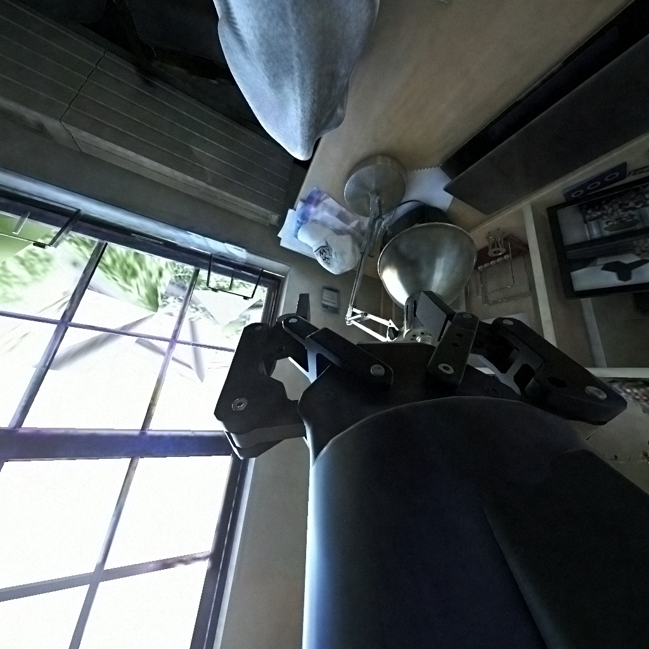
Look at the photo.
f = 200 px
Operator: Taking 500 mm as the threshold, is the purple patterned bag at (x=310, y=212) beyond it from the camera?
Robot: yes
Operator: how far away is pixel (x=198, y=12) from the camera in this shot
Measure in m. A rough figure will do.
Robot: 0.69 m
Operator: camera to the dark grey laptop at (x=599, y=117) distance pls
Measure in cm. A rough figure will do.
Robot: 36 cm
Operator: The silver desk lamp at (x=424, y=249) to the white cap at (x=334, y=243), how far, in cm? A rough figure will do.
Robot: 54 cm
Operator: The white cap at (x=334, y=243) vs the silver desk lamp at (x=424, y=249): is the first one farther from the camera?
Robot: yes
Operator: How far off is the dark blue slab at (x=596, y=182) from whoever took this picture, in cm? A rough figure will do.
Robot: 49 cm
